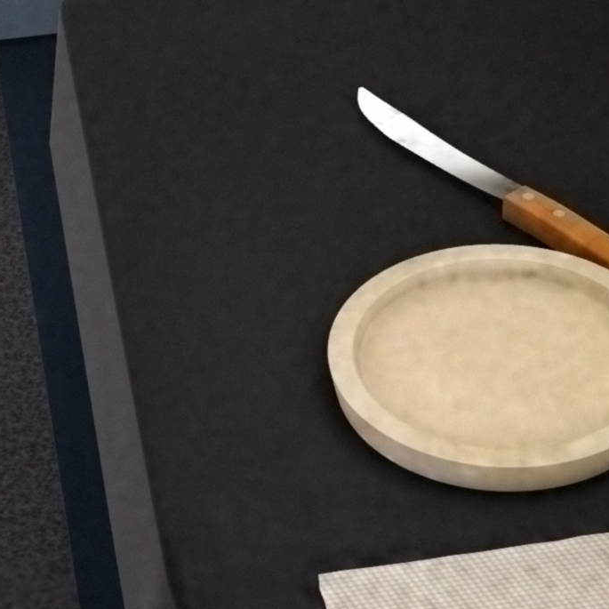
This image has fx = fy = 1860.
**Question:** need distance the knife at column 603, row 251 to the beige round plate at column 476, row 359
No need to be exact. Answer in a sentence.
**Answer:** I get 8 centimetres.

**Question:** Which is closer to where the photo was taken from, the knife at column 603, row 251 or the point at column 26, row 397? Tell me briefly.
**Answer:** Should be the knife at column 603, row 251.

**Question:** What's the camera's distance to the beige round plate at column 476, row 359? No need to be exact. Answer in a sentence.
**Answer:** I'd say 70 centimetres.

**Question:** Depth reading at the point at column 399, row 529? No need to be exact. Answer in a sentence.
**Answer:** Its depth is about 64 centimetres.

